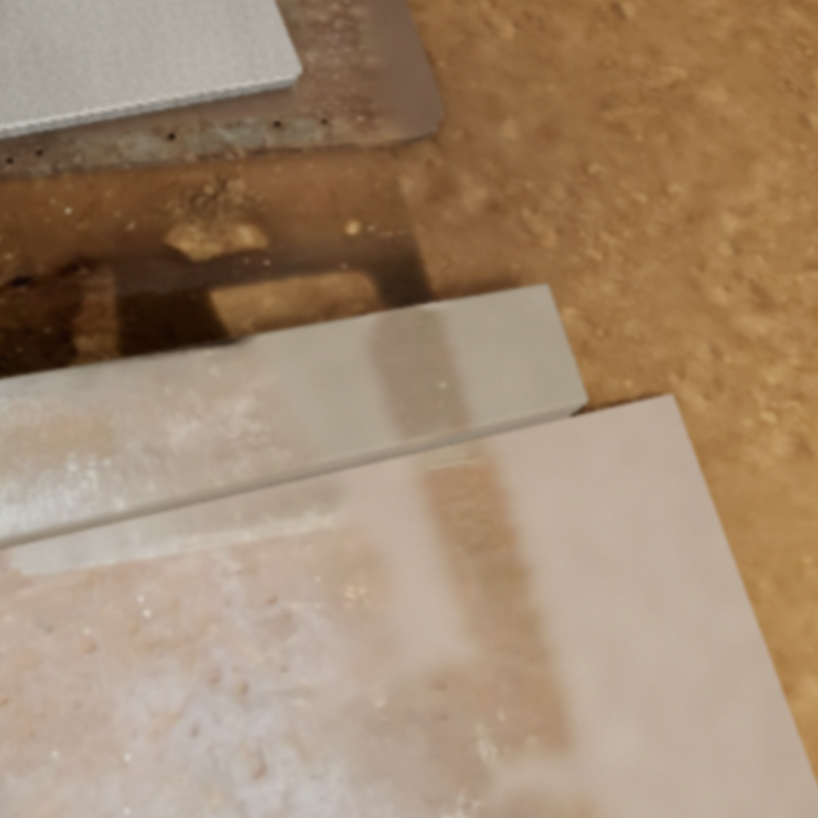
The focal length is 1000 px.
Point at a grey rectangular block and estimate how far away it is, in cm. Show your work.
Position in the image: (146, 411)
Opposite edges: (233, 337), (263, 486)
Apparent size = √((263 − 233)² + (486 − 337)²) = 152 px
Actual size ≈ 12.0 cm
Depth = focal length × actual size ÷ apparent size = 1000 × 12.0 ÷ 152 = 78.9 cm
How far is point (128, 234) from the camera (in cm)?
84.0
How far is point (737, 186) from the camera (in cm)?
104.4
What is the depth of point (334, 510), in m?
0.797
